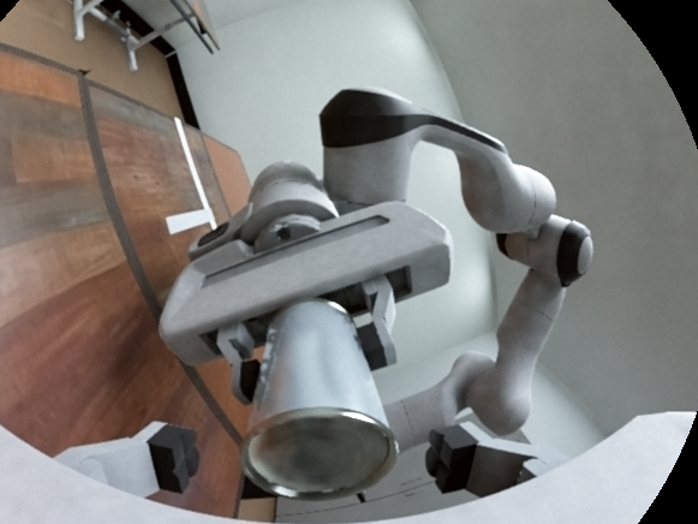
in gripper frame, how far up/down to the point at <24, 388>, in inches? Move 0.6 inches down.
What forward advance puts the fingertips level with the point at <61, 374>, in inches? Approximately 2.6 inches.
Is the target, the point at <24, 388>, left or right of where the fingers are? left
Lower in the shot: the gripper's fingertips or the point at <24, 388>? The gripper's fingertips are lower in the shot.
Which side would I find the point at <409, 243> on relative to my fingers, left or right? Right!
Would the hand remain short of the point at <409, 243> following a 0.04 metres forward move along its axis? Yes.
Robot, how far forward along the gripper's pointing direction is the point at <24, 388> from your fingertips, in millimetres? Close to 28 millimetres.
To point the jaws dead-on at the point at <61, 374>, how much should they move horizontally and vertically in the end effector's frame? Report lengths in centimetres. Move 19.3 centimetres left and 1.2 centimetres down.
